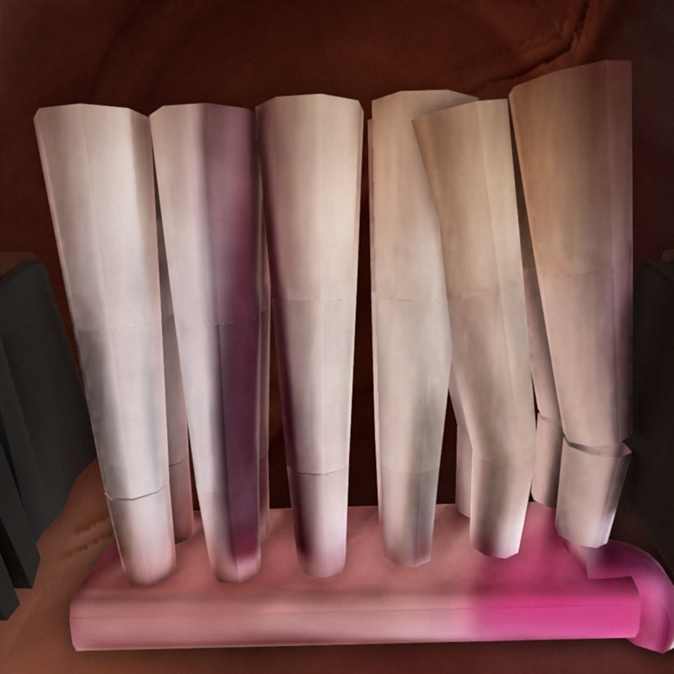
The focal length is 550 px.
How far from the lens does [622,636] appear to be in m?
0.06

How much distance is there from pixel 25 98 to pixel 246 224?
5.2 cm

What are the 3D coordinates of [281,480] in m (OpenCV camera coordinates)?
(-0.012, 0.032, 0.121)

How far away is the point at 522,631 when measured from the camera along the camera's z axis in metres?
0.06

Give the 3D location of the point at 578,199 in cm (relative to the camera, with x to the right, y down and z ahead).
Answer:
(2.3, -1.3, 5.2)

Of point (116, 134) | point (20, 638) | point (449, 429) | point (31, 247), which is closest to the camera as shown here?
point (116, 134)

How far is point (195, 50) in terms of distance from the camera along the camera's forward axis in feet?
0.34

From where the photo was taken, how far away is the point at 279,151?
53mm

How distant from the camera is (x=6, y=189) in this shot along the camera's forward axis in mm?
86

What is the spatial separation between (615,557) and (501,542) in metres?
0.01

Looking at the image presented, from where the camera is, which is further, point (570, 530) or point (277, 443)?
point (277, 443)

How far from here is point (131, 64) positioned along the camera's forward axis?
100 mm

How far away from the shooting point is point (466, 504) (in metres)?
0.07

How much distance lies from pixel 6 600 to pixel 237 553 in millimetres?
22

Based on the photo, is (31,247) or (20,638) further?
(31,247)

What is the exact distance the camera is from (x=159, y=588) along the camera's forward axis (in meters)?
0.06

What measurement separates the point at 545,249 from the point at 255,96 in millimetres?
73
